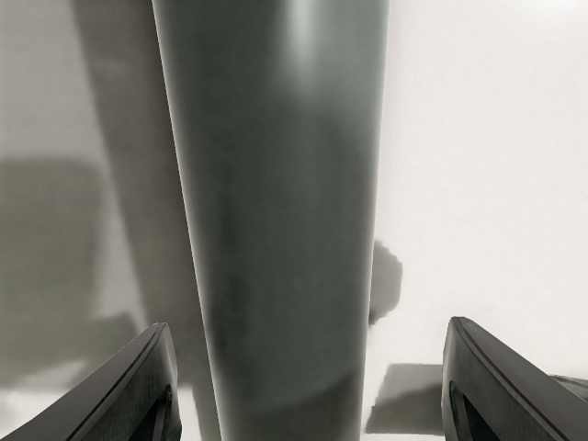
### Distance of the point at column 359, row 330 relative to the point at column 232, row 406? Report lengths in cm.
About 2.9 centimetres.

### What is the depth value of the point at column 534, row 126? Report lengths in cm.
About 9.6 centimetres.

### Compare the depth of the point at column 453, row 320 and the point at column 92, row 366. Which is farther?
The point at column 92, row 366.

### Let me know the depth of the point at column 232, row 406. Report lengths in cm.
About 9.2 centimetres.

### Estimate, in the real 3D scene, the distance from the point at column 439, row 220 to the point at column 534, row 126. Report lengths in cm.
About 2.7 centimetres.

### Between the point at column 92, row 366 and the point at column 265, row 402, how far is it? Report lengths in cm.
About 6.4 centimetres.

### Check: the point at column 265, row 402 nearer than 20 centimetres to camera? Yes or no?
Yes.

